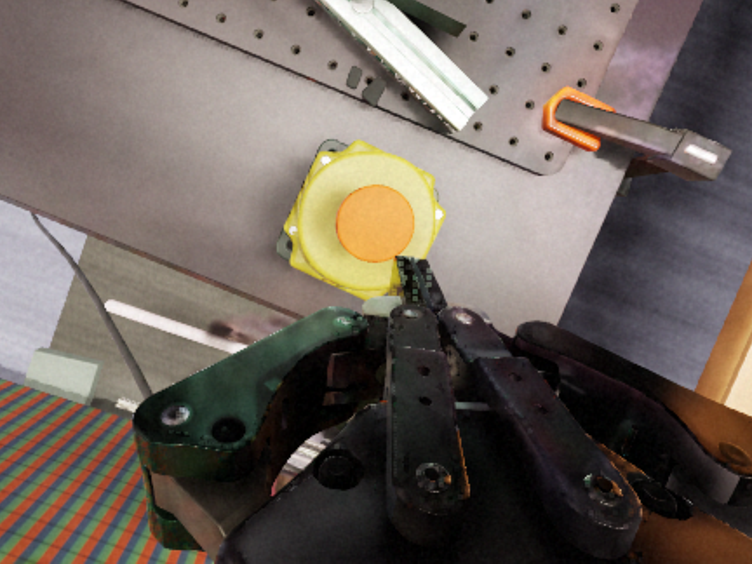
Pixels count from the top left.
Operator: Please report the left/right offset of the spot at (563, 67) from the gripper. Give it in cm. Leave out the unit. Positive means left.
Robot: -12.3
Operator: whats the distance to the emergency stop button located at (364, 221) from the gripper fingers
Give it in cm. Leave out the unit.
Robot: 7.3
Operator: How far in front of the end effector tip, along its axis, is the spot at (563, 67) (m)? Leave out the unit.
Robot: 0.185
